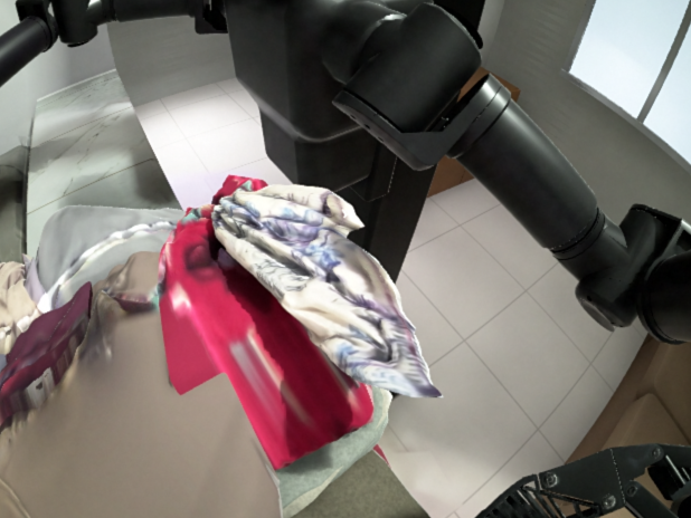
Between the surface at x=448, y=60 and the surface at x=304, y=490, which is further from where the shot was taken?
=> The surface at x=448, y=60.
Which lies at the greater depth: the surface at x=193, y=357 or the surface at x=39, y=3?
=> The surface at x=39, y=3.
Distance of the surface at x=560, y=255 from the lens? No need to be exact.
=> About 35 cm.
